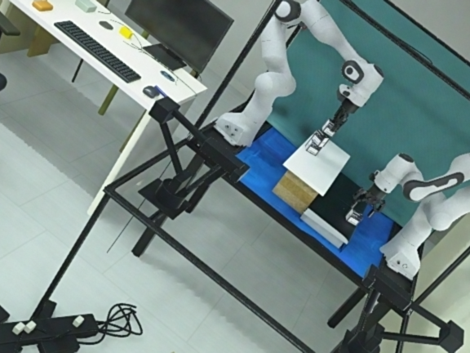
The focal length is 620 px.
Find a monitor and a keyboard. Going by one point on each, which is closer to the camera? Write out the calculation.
Monitor: at (189, 42), depth: about 322.9 cm
Keyboard: at (72, 33), depth: about 282.5 cm
Comparison: 282.5 < 322.9
Closer: keyboard
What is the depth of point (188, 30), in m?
3.210
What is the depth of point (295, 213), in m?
2.752
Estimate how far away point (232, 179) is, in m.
2.063
